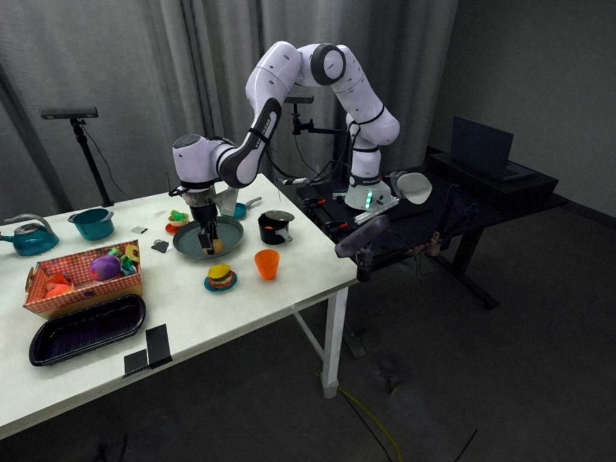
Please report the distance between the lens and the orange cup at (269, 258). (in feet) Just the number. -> 3.1
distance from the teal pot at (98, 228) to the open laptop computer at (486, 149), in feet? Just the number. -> 5.4
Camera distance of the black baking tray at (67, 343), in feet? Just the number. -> 2.4
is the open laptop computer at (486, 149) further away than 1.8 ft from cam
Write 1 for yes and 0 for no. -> 1
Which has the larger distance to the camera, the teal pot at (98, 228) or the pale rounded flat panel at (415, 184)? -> pale rounded flat panel
